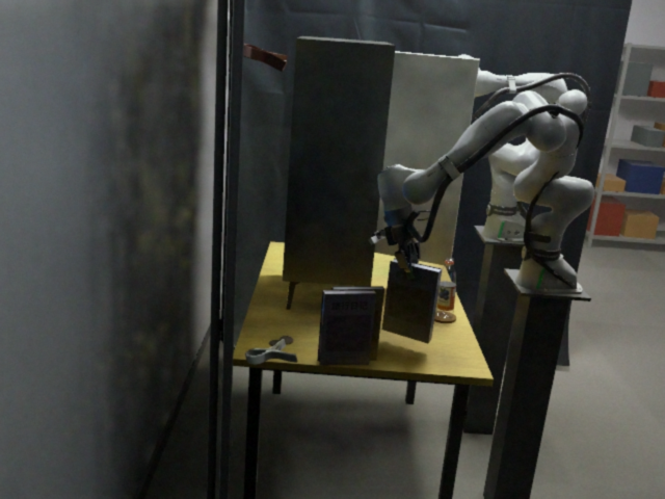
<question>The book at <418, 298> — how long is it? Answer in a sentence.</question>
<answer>Tip to tip, the book at <418, 298> measures about 25 cm.</answer>
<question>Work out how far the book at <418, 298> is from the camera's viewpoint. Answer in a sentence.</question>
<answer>The range from the camera to the book at <418, 298> is 219 cm.</answer>
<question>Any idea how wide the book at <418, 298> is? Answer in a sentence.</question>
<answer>For the book at <418, 298>, the width is 17 cm.</answer>
